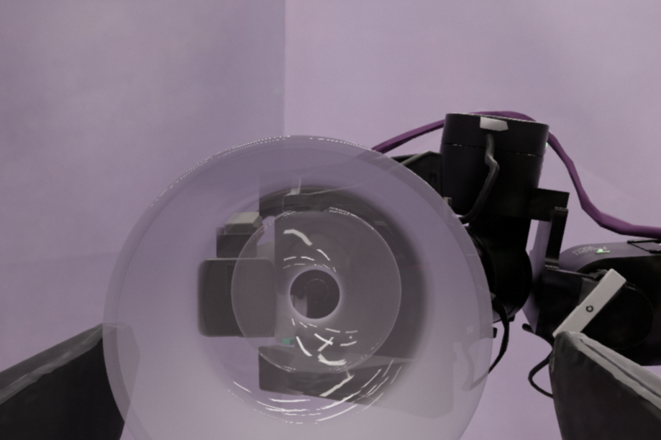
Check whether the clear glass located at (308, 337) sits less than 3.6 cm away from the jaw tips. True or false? False
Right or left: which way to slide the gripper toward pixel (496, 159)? Right
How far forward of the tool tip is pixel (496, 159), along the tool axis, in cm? Approximately 18.9 cm
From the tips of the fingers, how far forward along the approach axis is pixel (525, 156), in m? Approximately 0.192 m
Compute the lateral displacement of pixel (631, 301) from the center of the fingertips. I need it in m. 0.136 m right
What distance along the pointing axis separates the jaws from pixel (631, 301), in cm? Approximately 12.3 cm
